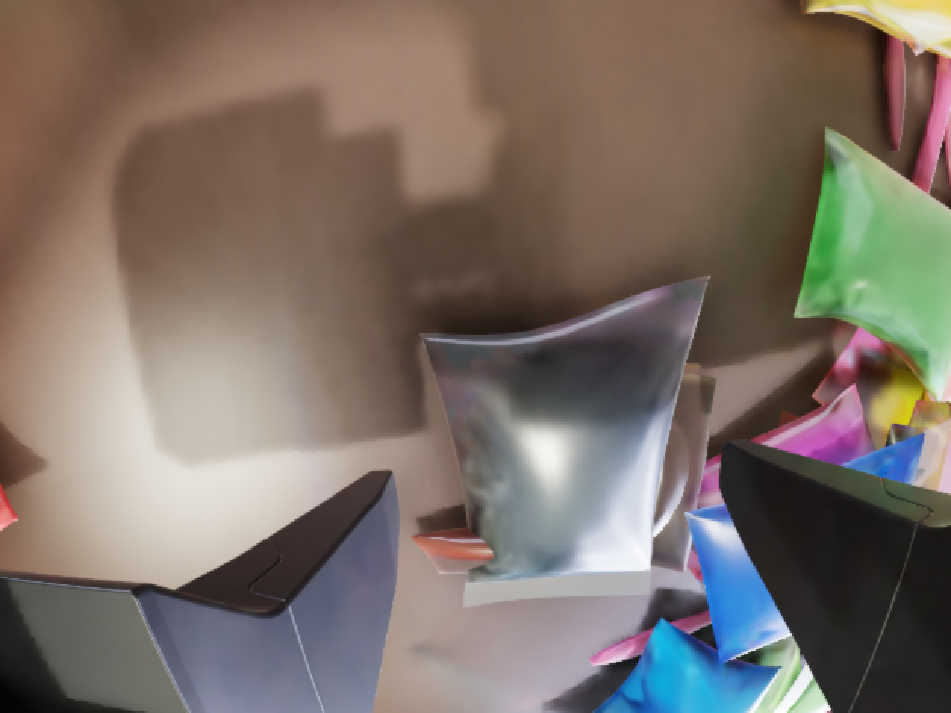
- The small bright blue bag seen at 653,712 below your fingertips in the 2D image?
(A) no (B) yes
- (B)
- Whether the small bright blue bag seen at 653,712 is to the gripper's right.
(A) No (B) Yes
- (B)
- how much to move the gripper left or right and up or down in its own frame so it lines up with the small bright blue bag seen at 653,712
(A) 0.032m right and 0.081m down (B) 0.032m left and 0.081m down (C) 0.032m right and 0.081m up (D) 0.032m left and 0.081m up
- (A)
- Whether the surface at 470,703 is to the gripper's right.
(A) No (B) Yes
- (A)
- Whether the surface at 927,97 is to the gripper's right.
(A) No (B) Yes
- (B)
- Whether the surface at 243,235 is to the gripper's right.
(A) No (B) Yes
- (A)
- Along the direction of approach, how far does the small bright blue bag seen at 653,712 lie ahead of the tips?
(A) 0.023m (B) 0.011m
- (B)
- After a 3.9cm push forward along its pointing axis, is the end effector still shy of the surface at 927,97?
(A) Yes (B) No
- (A)
